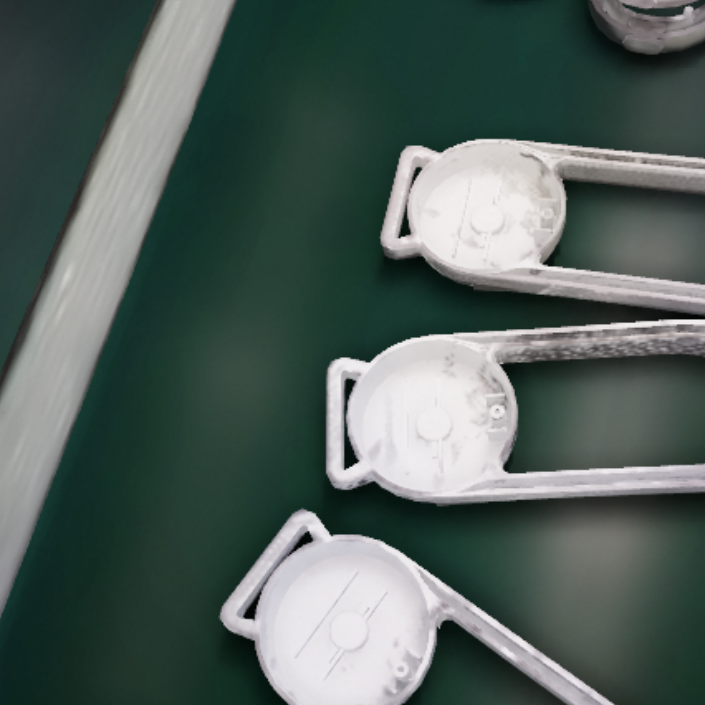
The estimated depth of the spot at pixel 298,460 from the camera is 411 mm.
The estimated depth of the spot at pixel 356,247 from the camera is 446 mm.
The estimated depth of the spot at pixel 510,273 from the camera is 415 mm.
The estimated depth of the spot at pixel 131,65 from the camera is 508 mm.
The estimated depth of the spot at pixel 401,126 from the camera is 468 mm.
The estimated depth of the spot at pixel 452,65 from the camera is 477 mm.
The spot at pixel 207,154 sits 479 mm from the camera.
